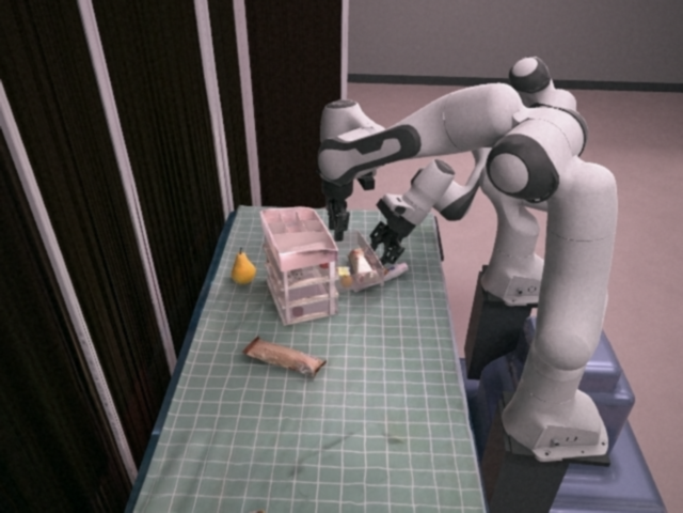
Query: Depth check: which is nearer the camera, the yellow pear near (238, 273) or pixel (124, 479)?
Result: Between pixel (124, 479) and the yellow pear near (238, 273), the nearer to the camera turns out to be pixel (124, 479).
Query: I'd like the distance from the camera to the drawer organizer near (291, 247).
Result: Seen from the camera, the drawer organizer near (291, 247) lies at a depth of 4.9 feet.
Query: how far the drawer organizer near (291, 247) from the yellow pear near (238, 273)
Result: As the crow flies, the drawer organizer near (291, 247) to the yellow pear near (238, 273) is 0.7 feet.
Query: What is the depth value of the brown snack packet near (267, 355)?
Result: The range from the camera to the brown snack packet near (267, 355) is 4.5 feet.
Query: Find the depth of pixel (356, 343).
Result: Relative to the camera, pixel (356, 343) sits at a depth of 4.8 feet.
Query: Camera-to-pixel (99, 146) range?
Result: Pixel (99, 146) has a depth from the camera of 4.2 feet.
